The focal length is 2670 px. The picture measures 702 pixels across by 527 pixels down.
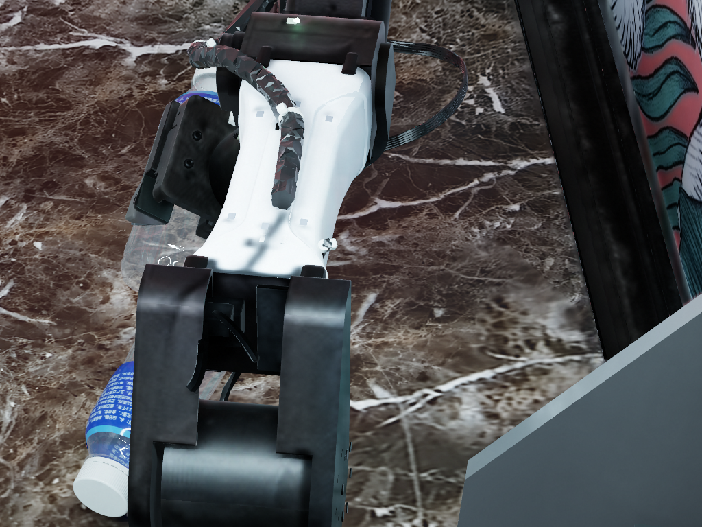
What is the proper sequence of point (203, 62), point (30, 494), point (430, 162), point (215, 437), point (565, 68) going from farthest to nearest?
point (565, 68)
point (430, 162)
point (30, 494)
point (203, 62)
point (215, 437)

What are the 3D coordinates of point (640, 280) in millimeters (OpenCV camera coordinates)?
(197, 12, 1820)

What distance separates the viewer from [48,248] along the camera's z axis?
5.875 feet

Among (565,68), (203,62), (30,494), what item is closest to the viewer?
(203,62)

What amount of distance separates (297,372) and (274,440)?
0.117 feet

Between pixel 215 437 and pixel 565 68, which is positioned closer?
pixel 215 437

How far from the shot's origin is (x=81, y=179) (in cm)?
183.2

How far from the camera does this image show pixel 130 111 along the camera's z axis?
6.146ft

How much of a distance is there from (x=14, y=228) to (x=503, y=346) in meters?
0.343

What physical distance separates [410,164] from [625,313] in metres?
0.180

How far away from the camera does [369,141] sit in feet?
4.338

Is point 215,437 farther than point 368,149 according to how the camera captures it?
No

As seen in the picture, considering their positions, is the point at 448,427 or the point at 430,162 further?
the point at 430,162

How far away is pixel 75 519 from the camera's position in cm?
164.4

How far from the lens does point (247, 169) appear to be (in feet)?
4.048

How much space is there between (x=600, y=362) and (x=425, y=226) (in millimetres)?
162

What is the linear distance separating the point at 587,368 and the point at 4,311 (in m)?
0.383

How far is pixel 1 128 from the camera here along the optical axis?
186.5cm

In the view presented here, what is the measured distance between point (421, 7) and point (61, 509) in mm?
499

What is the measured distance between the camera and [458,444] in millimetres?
1676

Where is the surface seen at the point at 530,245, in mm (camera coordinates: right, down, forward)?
(120, -12, 1784)

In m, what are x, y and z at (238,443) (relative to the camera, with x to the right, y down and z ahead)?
(-0.049, 0.078, 1.164)

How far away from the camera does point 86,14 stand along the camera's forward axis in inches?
76.32
